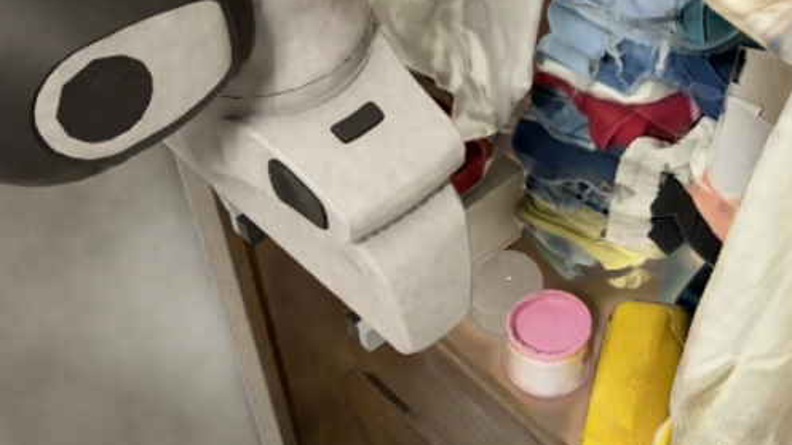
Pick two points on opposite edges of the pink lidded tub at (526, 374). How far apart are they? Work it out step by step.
Real size ≈ 6.6 cm
Opposite edges: (506, 368), (587, 371)
Size in the image = √((587 − 506)² + (371 − 368)²) = 81 px
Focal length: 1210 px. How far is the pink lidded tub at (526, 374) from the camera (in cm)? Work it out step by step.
Distance = focal length × real size / size in the image = 1210 × 6.6 / 81 = 98.6 cm
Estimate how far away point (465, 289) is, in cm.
50.8
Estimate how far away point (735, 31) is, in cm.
80.6
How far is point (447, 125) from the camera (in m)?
0.467
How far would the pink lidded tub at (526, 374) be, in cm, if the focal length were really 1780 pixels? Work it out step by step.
Distance = focal length × real size / size in the image = 1780 × 6.6 / 81 = 145.0 cm
